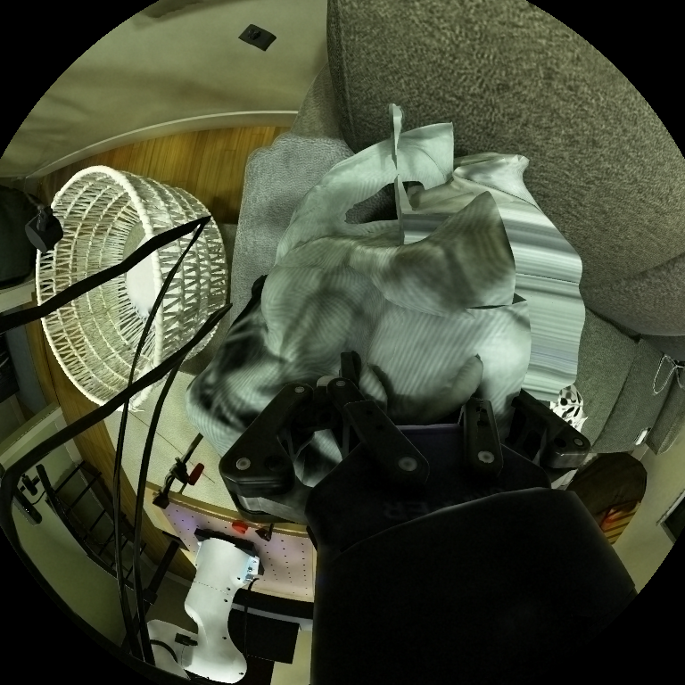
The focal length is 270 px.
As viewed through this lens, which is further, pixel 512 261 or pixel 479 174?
pixel 479 174

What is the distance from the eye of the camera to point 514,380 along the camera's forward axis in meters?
0.103

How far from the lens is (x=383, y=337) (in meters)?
0.115

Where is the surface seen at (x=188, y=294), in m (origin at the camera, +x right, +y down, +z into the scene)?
(-0.435, -0.135, 0.663)

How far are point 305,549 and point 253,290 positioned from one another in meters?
0.643

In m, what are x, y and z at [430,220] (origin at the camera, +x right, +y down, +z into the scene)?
(0.068, -0.095, 0.186)

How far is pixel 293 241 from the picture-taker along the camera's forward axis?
0.825 feet

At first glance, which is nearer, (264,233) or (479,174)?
(479,174)

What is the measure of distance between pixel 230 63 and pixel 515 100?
725 millimetres

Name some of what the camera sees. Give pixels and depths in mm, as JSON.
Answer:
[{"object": "white woven basket", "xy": [165, 208], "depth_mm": 348}]

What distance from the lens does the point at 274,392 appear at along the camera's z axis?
155 mm

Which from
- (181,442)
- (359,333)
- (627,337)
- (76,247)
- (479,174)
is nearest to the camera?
(359,333)

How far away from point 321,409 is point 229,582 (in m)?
0.690

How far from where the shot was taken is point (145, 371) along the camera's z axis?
0.442 m

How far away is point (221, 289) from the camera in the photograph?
1.837 feet

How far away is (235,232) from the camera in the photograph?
605mm

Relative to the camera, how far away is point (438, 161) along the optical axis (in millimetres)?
199

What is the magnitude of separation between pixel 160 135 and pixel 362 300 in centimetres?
145.3
